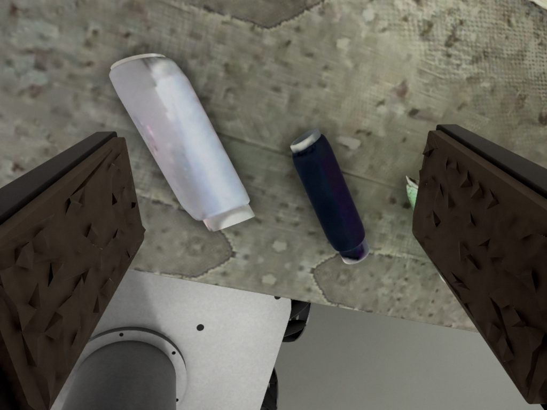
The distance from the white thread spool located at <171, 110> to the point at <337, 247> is eight centimetres.
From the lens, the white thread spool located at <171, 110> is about twelve centimetres away.
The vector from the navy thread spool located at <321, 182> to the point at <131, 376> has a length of fifty centimetres.
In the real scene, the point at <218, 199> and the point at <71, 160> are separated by seven centimetres, point to point.
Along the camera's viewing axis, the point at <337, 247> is fifteen centimetres out.
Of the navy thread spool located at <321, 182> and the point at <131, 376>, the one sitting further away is the point at <131, 376>.
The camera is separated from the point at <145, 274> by fifty-nine centimetres.
